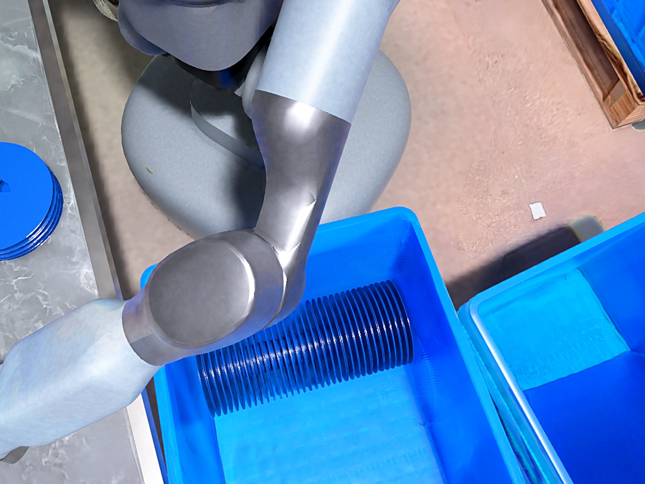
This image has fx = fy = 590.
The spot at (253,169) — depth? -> 1152 millimeters
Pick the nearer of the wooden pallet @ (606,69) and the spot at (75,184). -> The spot at (75,184)
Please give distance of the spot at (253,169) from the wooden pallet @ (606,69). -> 1023 millimeters
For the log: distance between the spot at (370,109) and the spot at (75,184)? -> 584 millimeters
